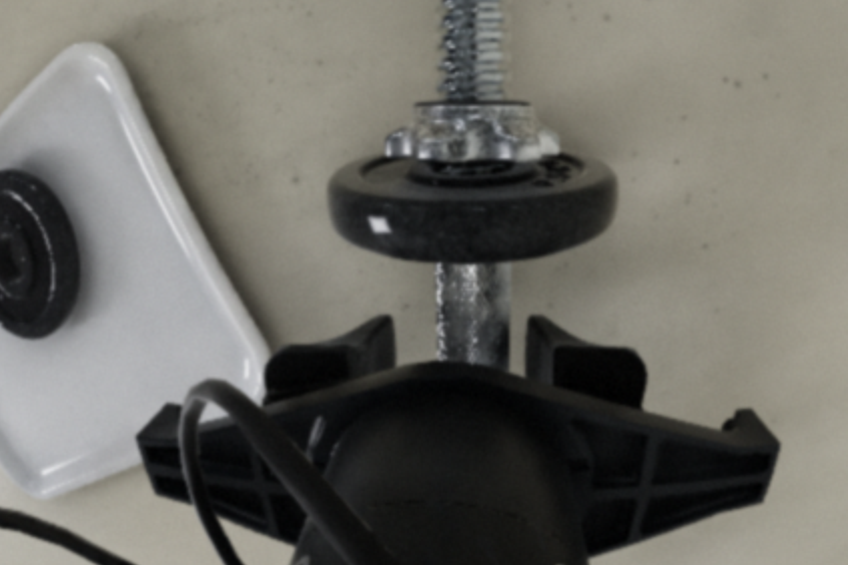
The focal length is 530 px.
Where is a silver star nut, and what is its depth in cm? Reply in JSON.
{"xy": [424, 135], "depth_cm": 14.5}
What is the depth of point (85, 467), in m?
0.242
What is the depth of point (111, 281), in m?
0.220
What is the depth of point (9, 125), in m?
0.190
